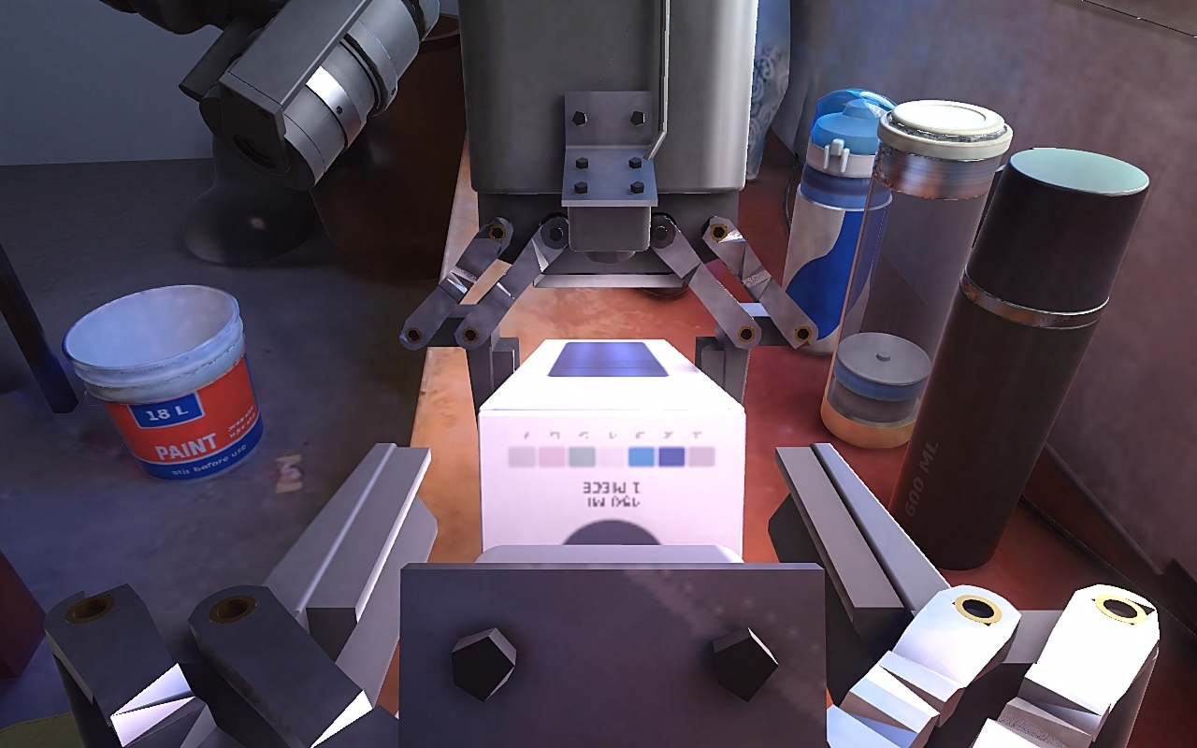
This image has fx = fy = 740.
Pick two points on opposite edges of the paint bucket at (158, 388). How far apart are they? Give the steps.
Physical size ≈ 39.1 cm
Edges: (141, 291), (186, 480)
Apparent size = √((186 - 141)² + (480 - 291)²) = 194 px
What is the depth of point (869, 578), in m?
0.119
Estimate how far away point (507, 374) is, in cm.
26.9
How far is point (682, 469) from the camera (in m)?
0.189
